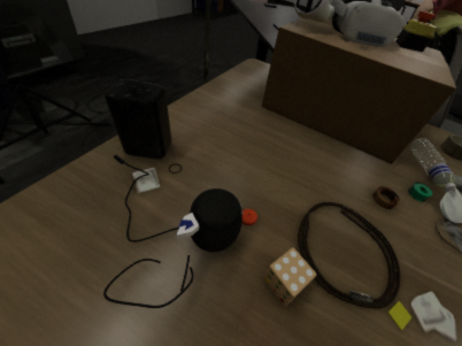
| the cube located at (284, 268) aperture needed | 7.6 cm |
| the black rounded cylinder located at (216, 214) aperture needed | 9.3 cm |
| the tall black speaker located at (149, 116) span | 17.3 cm |
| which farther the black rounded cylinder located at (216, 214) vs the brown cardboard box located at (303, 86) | The brown cardboard box |
